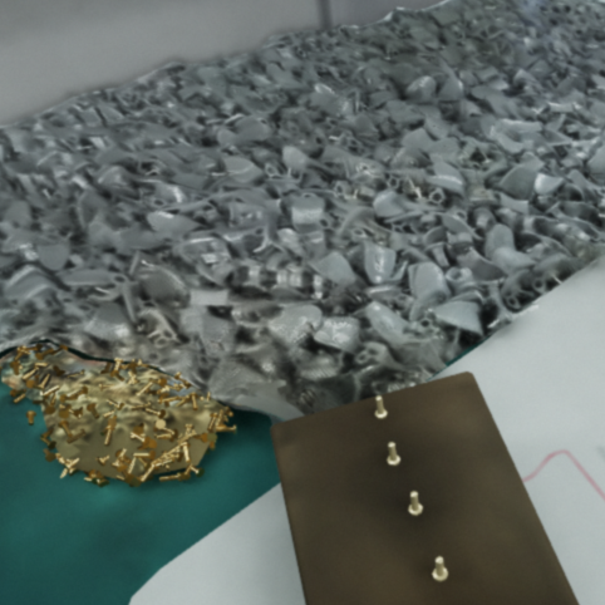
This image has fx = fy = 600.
How far is the spot at pixel (438, 181) from me, looking through this camera, in centimeters? A rough figure will do. Write numbers in words.
Answer: thirty-nine centimetres
How far is the spot at pixel (274, 182) from me, looking through this camera, in centimeters? A rough figure will do. Write numbers in words.
Answer: forty-four centimetres
How far is the spot at pixel (598, 25) from me, looking through this camera, in centimeters? A rough figure will do. Write numbers in words.
Answer: seventy centimetres
